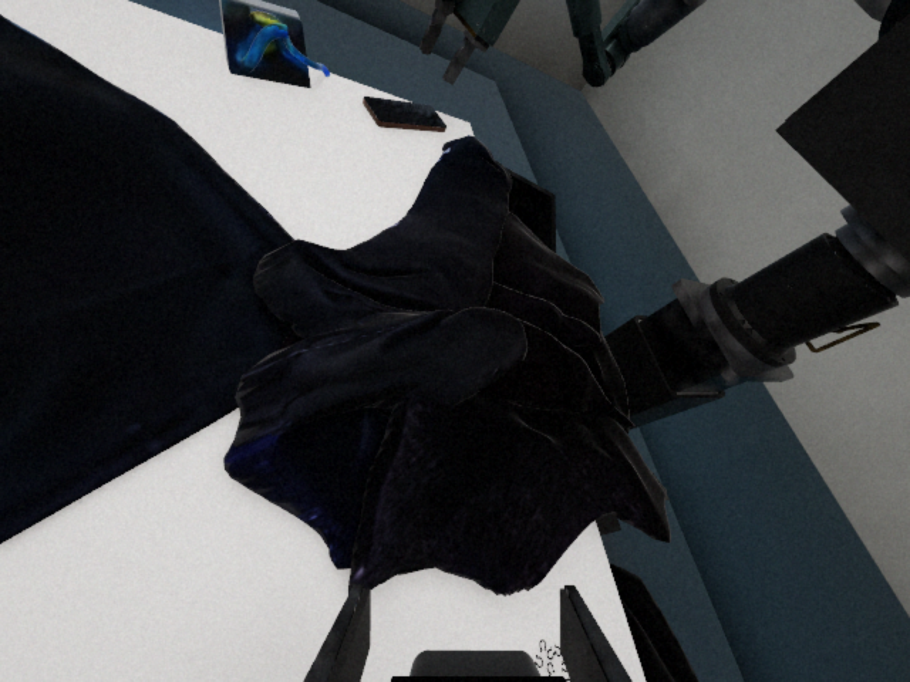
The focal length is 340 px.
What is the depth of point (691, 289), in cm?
46.8
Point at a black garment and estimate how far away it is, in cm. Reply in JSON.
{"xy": [423, 402], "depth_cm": 28.6}
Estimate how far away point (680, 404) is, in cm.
51.7
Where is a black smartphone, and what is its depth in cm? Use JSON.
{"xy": [384, 108], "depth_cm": 63.8}
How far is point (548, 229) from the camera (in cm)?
133.1
